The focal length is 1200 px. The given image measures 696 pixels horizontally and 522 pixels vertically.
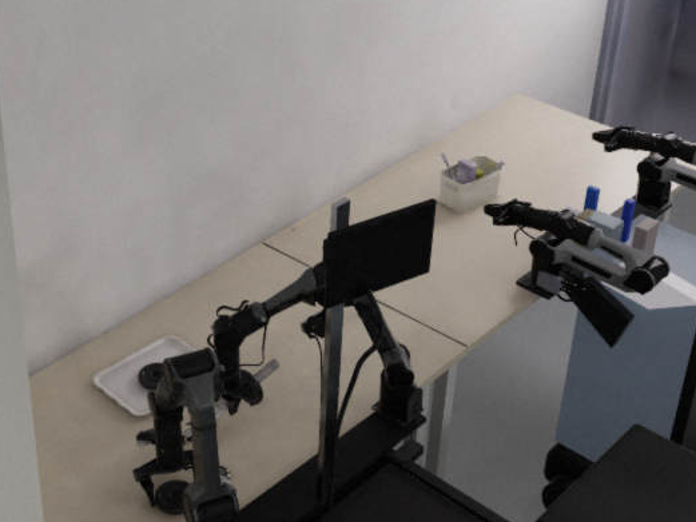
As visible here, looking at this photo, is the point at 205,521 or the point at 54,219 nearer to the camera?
the point at 205,521

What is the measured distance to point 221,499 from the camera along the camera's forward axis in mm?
2326

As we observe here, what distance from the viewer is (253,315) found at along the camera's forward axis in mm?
2583

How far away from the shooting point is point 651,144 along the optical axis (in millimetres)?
3563

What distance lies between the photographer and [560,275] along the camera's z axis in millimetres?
3224

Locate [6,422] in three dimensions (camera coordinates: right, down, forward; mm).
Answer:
(-444, 211, 1544)

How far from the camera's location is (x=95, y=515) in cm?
253.6

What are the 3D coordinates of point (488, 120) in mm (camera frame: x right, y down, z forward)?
(483, -484, 4149)

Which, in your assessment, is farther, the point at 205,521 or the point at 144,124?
the point at 144,124

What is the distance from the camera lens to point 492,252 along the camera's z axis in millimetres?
3459

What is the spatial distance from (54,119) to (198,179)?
1.854 feet

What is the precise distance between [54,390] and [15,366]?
1.379 meters

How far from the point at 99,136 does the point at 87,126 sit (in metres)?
0.053

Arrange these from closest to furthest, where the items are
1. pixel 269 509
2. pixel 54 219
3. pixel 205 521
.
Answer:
pixel 205 521 < pixel 269 509 < pixel 54 219

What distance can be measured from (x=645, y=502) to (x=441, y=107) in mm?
1515

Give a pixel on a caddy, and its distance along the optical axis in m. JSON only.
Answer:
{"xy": [470, 194], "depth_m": 3.616}

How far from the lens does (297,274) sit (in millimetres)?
3316

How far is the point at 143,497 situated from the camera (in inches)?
101.94
